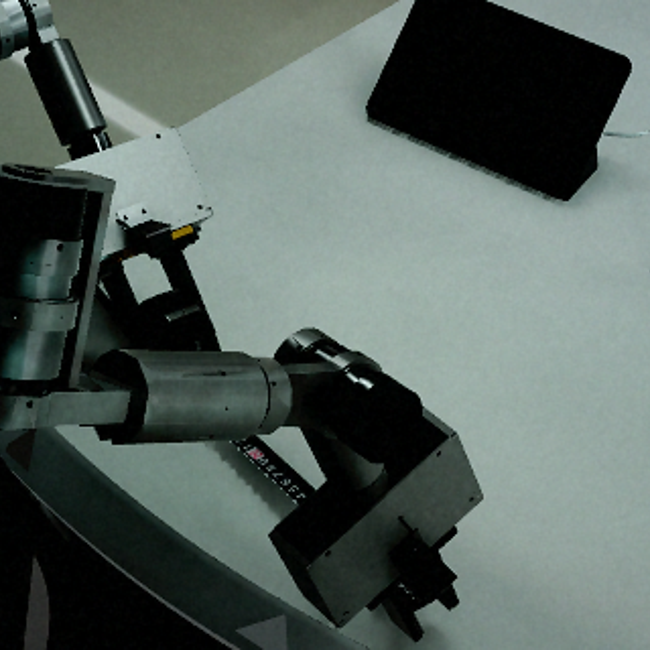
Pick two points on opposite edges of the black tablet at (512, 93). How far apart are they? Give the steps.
True size ≈ 23.2 cm
Edge pixels: (394, 42), (603, 132)
Apparent size = sqrt((603 - 394)^2 + (132 - 42)^2) = 228 px
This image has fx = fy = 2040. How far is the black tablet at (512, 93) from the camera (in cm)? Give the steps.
Distance from the camera = focal length * true size / apparent size = 2040 * 23.2 / 228 = 207.6 cm
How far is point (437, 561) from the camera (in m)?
1.432
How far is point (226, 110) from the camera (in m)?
2.029
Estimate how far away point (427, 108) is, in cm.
201.4
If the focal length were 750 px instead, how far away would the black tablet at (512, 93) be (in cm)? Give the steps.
Distance from the camera = focal length * true size / apparent size = 750 * 23.2 / 228 = 76.3 cm
